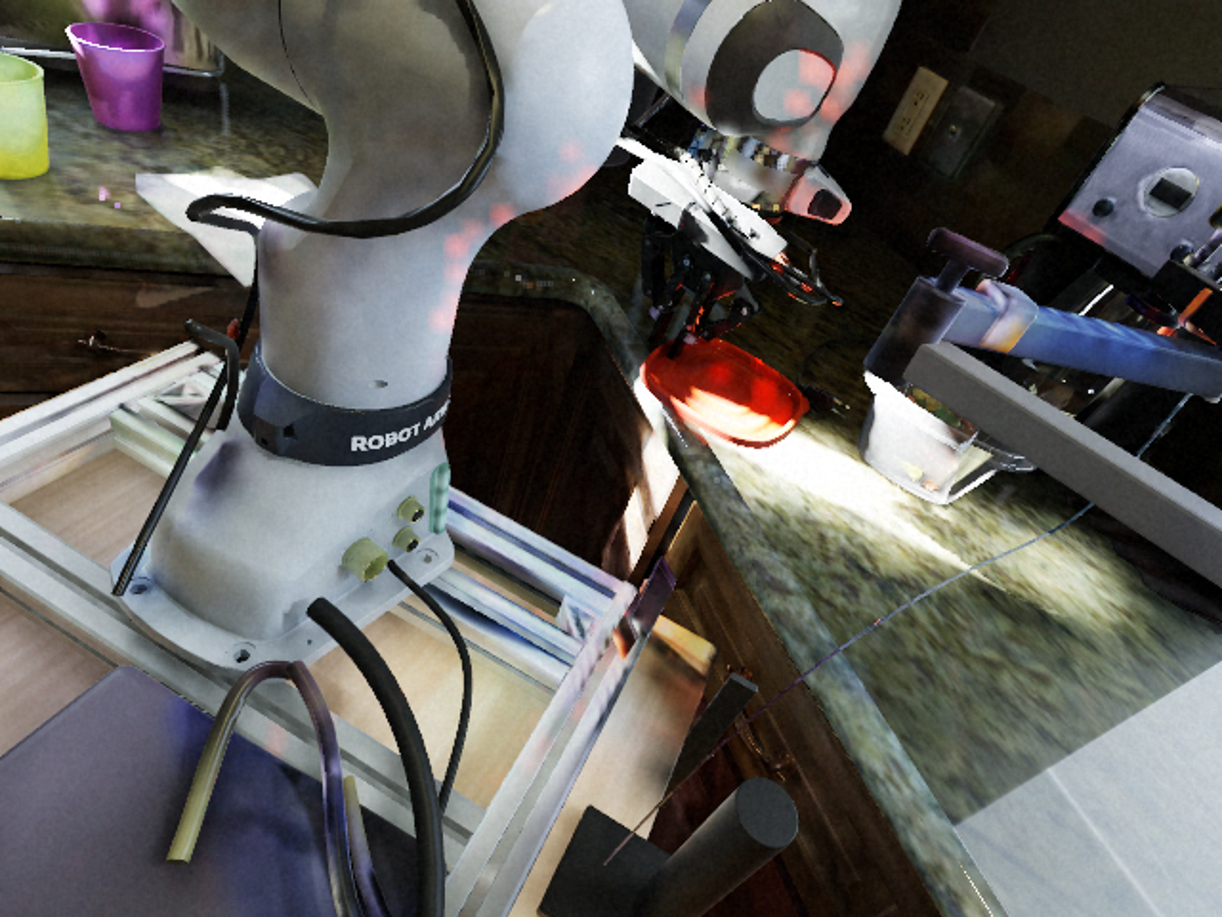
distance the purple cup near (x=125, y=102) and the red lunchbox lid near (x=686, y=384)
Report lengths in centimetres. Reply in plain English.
The distance from the purple cup near (x=125, y=102) to the red lunchbox lid near (x=686, y=384) is 65.5 centimetres.
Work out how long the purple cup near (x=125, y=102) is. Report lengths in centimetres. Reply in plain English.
The overall length of the purple cup near (x=125, y=102) works out to 10.9 centimetres.
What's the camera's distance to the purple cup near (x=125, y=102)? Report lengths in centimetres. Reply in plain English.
The depth at the purple cup near (x=125, y=102) is 71.4 centimetres.
